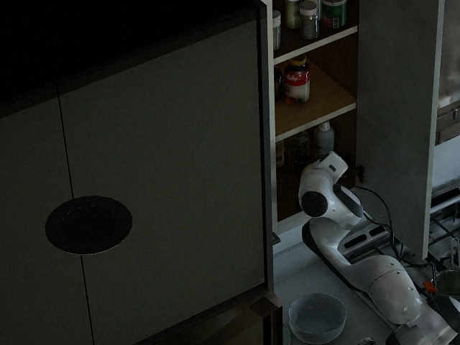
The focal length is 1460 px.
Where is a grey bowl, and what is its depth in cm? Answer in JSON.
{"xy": [329, 321], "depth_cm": 452.7}
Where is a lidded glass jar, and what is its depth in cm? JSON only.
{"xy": [305, 21], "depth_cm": 373.9}
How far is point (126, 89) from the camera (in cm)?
285.1
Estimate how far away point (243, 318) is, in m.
3.348
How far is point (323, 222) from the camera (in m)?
3.772
